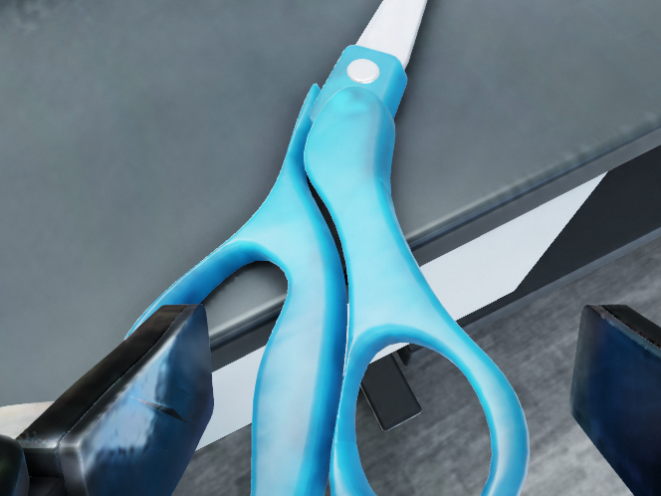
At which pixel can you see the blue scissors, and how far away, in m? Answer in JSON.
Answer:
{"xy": [296, 421], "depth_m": 0.087}

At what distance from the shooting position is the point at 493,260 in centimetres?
25.2

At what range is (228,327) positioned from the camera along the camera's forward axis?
0.348ft

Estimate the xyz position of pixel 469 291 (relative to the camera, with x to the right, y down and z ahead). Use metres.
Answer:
(0.086, 0.027, 0.286)

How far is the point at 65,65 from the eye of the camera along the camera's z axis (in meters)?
0.148

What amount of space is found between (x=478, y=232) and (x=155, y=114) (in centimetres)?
9.9

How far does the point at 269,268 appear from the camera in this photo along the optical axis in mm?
112

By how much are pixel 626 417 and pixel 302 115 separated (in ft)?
0.314

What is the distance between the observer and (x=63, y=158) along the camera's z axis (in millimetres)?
131

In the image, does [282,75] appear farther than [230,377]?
No

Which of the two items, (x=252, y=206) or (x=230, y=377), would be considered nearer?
(x=252, y=206)

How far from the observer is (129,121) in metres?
0.136

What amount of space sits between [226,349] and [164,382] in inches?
1.93

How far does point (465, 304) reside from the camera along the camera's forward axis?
310mm

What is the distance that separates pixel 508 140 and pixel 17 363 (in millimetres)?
131

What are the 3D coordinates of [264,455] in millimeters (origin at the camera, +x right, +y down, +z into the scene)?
(-12, 37, 84)

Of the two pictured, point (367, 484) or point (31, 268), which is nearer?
point (367, 484)

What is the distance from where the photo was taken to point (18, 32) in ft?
0.510
